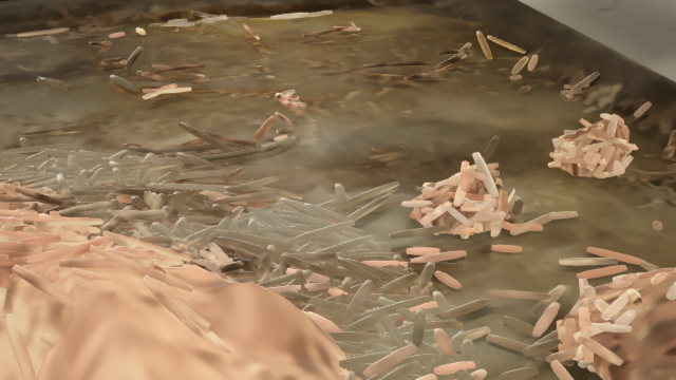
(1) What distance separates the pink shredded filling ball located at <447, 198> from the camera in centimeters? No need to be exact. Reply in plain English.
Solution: The depth of the pink shredded filling ball located at <447, 198> is 43 cm.
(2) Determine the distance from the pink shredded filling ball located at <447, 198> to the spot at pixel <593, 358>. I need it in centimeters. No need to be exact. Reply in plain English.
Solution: Taking depth into account, the pink shredded filling ball located at <447, 198> and the spot at pixel <593, 358> are 11 cm apart.
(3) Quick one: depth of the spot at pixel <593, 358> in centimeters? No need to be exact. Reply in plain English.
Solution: The distance from the camera to the spot at pixel <593, 358> comes out to 35 cm.
